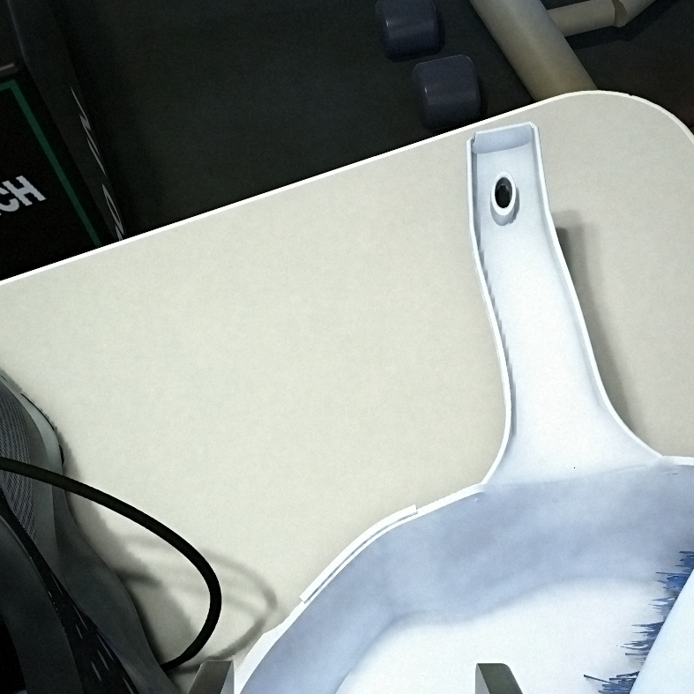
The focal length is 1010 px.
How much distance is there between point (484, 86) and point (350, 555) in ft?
4.698

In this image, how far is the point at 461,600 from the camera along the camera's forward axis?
1.128 ft

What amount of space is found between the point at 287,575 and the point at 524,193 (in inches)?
6.46

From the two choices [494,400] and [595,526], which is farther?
[494,400]

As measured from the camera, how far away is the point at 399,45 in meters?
1.643

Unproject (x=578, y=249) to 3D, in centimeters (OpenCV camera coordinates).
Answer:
(9.8, -4.1, 42.8)

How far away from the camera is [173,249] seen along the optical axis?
44.9 cm

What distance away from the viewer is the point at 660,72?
162.4 centimetres

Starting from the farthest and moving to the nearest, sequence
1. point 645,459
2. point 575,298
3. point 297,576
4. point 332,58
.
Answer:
point 332,58, point 297,576, point 575,298, point 645,459

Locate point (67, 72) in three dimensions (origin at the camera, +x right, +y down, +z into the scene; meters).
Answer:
(-0.431, -0.423, 1.571)

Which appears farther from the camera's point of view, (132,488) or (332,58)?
(332,58)

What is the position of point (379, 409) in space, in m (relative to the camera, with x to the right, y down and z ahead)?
(0.013, 0.025, 0.397)

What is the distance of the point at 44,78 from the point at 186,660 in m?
0.997

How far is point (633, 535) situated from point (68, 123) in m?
1.092

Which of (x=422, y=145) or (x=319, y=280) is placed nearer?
(x=319, y=280)

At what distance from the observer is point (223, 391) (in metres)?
0.408

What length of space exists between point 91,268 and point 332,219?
109mm

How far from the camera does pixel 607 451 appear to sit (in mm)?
324

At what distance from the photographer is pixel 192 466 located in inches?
15.44

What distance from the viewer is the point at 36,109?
1092 mm

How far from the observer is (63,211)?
1.225 meters

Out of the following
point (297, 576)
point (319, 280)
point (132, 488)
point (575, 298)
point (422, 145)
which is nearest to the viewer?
point (575, 298)

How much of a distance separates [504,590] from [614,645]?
0.040 meters
